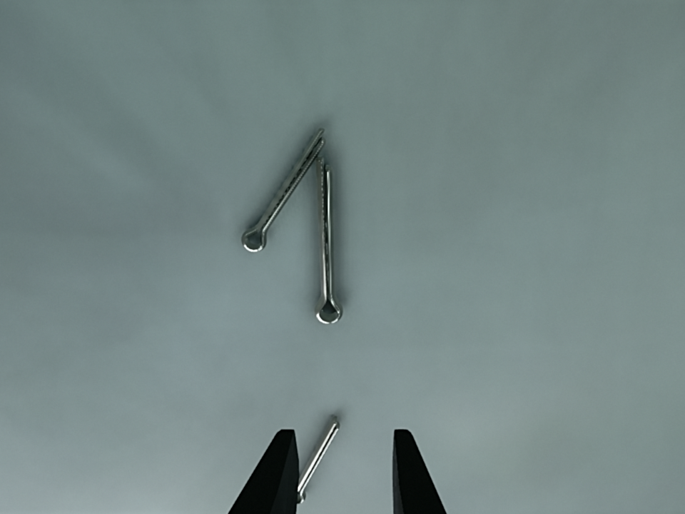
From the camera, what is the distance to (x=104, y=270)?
142 mm

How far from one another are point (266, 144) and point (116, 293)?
0.222 feet

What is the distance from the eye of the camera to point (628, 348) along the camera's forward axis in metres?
0.151

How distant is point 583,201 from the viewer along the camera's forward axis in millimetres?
125

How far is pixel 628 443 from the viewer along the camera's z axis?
175 mm

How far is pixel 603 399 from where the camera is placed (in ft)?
0.536

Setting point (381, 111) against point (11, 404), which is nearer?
point (381, 111)

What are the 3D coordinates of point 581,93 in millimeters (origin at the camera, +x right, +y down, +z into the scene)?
(58, -40, 111)

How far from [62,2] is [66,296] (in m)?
0.082

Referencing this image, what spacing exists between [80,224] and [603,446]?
0.640ft

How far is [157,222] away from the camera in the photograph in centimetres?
13.3

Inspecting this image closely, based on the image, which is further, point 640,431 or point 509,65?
point 640,431

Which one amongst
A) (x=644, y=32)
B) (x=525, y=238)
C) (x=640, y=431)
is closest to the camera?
(x=644, y=32)

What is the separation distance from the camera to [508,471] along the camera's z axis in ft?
0.608

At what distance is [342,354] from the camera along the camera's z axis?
0.512ft

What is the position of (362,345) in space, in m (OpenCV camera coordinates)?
(0.007, 0.029, 0.154)
